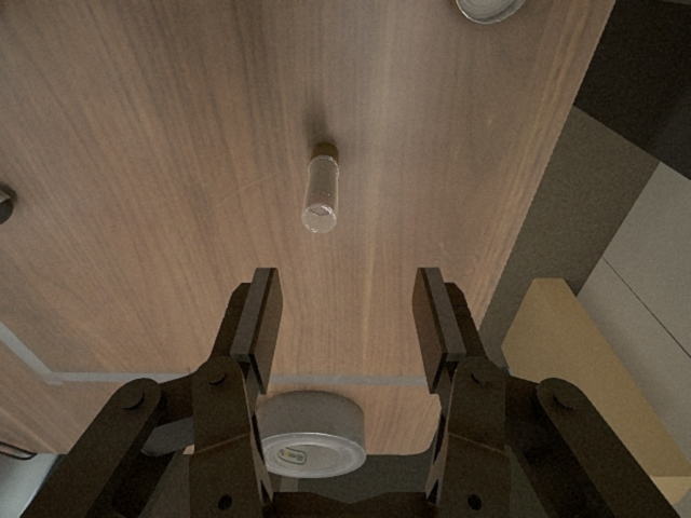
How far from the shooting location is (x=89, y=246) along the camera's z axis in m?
0.272

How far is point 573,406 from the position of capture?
0.081 meters

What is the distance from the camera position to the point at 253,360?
9.7 centimetres

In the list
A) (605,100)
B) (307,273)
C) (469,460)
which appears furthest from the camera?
(605,100)

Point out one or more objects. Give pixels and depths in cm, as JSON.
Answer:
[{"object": "gray tape roll", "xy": [313, 421], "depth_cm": 38.5}]

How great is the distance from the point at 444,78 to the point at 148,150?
7.25 inches

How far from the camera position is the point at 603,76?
0.492 meters

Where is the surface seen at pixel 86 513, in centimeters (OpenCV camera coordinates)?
(-4.9, 4.8, 6.7)

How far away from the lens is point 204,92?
19.9cm

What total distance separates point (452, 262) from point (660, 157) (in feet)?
1.058

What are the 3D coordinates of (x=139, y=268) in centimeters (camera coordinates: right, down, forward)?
(-16.8, 0.7, 28.7)

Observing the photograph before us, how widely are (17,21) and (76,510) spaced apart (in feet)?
0.757

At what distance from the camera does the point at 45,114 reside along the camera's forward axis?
0.207 meters

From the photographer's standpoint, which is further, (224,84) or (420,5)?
(224,84)

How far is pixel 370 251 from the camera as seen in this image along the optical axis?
27.7cm

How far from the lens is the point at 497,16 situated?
172mm

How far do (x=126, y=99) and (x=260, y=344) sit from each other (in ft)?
0.603

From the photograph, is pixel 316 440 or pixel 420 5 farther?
pixel 316 440
